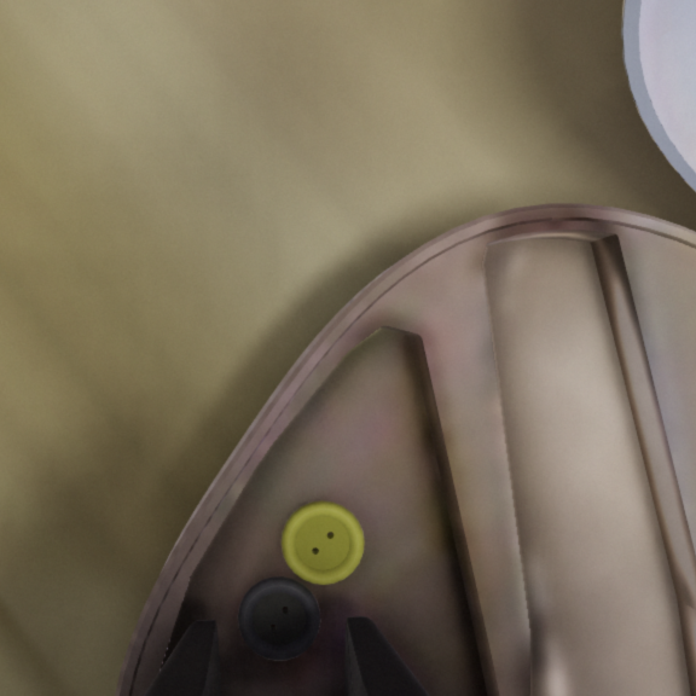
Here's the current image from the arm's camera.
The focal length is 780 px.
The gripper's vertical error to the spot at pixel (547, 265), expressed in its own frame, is 4.6 cm up.
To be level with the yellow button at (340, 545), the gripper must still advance 0.9 cm.
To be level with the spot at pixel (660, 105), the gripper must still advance 2.7 cm.
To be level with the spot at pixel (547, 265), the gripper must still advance 2.5 cm.
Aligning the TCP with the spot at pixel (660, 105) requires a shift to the right.
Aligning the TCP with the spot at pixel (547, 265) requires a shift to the right.
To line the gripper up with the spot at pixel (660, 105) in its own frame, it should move 4.9 cm right and 6.7 cm up.
